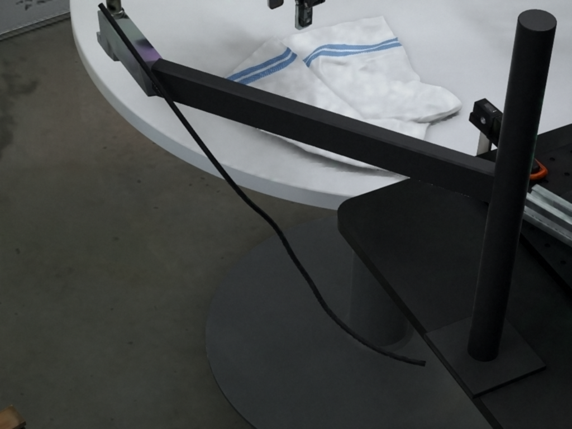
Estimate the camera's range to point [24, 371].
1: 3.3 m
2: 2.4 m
2
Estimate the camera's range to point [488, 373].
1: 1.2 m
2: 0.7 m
1
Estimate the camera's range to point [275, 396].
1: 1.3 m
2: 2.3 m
2
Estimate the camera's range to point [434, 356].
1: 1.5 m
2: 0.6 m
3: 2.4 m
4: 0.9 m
3
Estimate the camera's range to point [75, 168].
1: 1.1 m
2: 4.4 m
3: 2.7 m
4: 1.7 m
3
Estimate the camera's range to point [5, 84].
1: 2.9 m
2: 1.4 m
1
